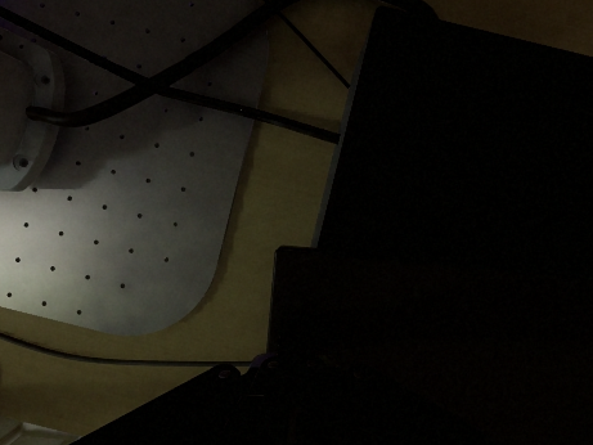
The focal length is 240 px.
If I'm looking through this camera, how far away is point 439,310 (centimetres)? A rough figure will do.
15 centimeters.
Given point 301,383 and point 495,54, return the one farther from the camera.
Point 495,54.
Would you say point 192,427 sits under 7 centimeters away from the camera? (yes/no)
No.
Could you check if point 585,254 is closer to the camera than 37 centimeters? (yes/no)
Yes.
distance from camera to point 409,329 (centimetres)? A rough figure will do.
15 centimeters.
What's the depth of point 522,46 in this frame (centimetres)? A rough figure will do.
16 centimeters.
